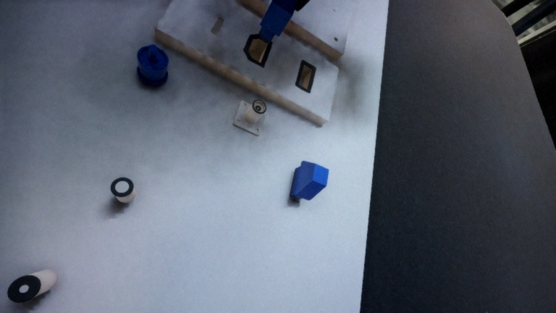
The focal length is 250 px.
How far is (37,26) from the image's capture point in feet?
0.38

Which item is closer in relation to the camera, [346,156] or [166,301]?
[166,301]

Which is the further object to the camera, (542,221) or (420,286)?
(542,221)

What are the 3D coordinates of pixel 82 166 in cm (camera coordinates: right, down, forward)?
(-8.6, 0.4, 10.9)

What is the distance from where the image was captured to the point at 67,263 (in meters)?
0.10

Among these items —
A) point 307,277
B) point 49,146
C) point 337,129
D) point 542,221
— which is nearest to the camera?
point 49,146

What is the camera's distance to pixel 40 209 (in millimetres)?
99

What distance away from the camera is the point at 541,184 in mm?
326

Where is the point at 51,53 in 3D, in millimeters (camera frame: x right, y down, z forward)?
(-105, -48, 116)

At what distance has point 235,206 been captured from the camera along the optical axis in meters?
0.13

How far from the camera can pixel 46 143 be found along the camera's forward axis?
0.10 m

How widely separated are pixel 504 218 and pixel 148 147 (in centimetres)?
34.0

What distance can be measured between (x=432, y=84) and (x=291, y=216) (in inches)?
9.36

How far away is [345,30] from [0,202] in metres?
0.23

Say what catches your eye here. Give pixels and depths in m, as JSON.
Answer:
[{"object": "small blue cylinder", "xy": [158, 61], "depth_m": 0.123}, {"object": "small blue block", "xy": [305, 188], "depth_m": 0.134}]

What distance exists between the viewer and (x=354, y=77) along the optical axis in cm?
20.8

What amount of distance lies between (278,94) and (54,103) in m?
0.11

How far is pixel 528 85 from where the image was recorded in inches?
16.22
